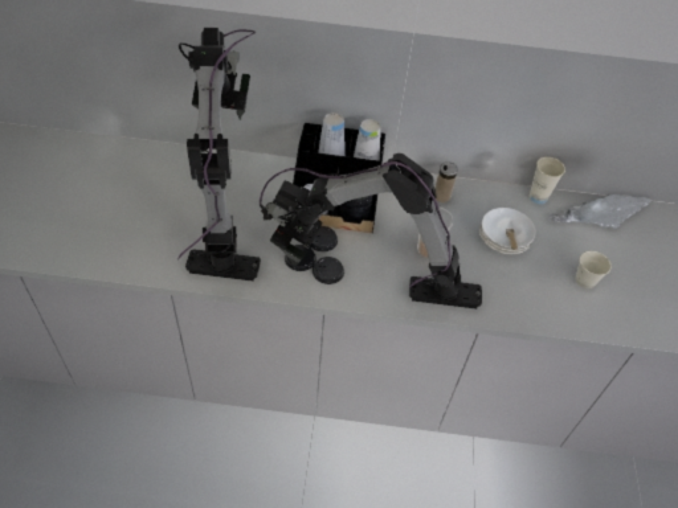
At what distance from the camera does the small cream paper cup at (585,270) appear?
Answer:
6.1 feet
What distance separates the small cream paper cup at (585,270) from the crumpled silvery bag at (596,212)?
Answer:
1.1 feet
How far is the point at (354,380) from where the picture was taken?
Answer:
7.5 feet
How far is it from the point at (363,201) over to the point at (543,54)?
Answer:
2.1 feet
